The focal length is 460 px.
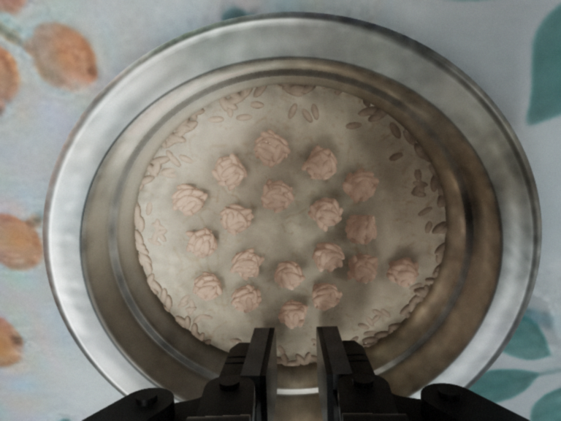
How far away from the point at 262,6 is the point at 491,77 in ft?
0.24

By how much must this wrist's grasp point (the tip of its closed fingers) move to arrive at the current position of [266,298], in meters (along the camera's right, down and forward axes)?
(-0.010, -0.019, 0.011)

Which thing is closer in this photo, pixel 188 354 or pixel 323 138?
pixel 323 138

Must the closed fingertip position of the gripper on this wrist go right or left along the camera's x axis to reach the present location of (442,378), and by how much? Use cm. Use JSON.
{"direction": "right", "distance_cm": 4.5}

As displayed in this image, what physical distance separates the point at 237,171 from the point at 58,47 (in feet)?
0.23

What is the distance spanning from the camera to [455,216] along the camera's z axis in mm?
139

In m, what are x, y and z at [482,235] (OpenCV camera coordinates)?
(0.058, 0.007, 0.131)

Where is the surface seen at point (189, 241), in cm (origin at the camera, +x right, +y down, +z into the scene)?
(-2.9, 1.0, 14.4)

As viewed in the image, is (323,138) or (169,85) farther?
(323,138)

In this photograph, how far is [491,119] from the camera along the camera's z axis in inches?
4.30

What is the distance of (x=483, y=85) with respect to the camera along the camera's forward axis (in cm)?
14.5

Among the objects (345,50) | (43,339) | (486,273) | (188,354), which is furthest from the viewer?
(43,339)

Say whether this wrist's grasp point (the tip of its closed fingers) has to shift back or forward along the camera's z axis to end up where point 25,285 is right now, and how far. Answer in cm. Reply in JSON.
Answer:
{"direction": "forward", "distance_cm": 2.8}

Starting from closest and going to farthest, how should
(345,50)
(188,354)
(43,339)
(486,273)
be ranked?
(345,50) < (486,273) < (188,354) < (43,339)

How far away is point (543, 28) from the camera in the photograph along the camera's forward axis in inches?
5.43

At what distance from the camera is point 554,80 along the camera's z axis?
144 millimetres

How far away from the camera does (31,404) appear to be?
0.20 meters

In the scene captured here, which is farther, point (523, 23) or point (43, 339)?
point (43, 339)

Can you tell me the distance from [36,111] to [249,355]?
4.08 inches

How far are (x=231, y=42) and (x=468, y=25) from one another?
0.08 meters

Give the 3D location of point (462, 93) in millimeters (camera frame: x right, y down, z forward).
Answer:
(43, -27, 107)

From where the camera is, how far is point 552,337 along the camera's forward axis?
0.18m

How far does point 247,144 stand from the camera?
0.14m

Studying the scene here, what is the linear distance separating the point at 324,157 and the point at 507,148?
4.7 centimetres

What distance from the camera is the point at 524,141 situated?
151mm

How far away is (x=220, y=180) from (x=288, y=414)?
3.25 inches

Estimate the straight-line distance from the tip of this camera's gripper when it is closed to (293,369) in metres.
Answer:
0.02
